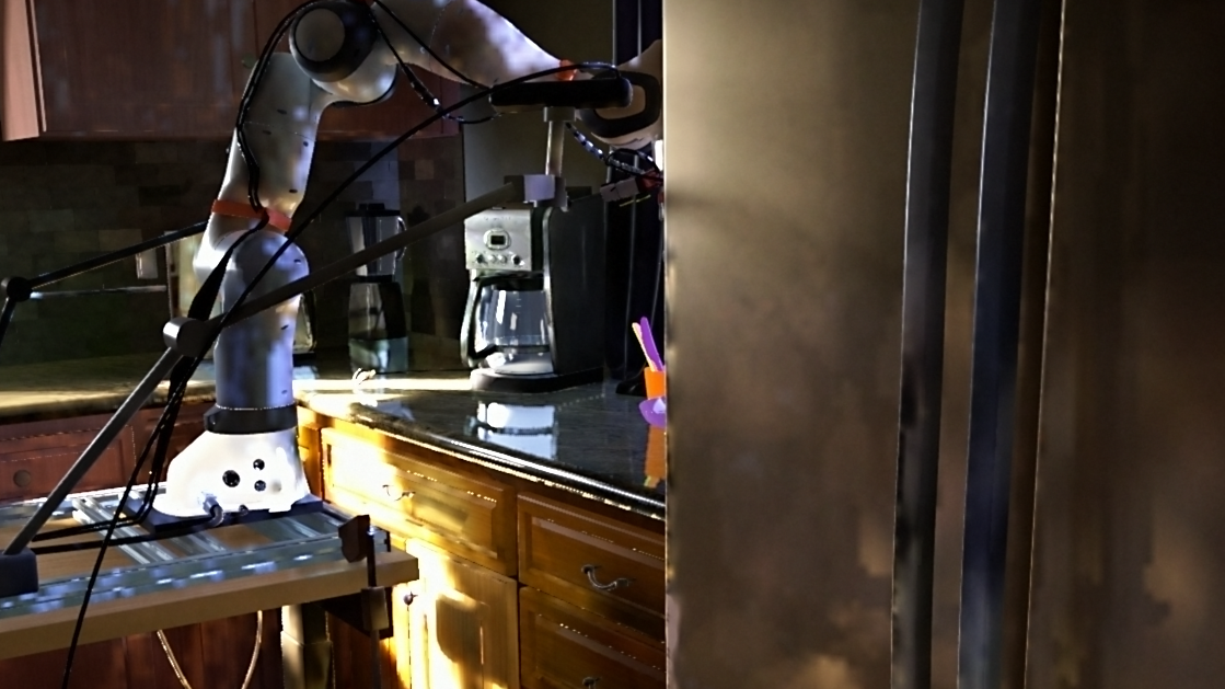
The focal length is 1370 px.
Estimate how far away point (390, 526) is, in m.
2.395
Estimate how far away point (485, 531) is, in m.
2.119
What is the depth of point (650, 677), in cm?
180.6
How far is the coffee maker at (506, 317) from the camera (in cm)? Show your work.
True size ~ 17.3 cm
Edge pixels: (506, 278), (506, 372)
Size in pixels = 372 - 278 = 94 px
Depth = focal length * true size / size in pixels = 1370 * 17.3 / 94 = 252.1 cm
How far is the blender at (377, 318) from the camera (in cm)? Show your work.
True size ~ 13.9 cm
Edge pixels: (376, 283), (378, 340)
Size in pixels = sqrt((378 - 376)**2 + (340 - 283)**2) = 57 px
Depth = focal length * true size / size in pixels = 1370 * 13.9 / 57 = 334.1 cm
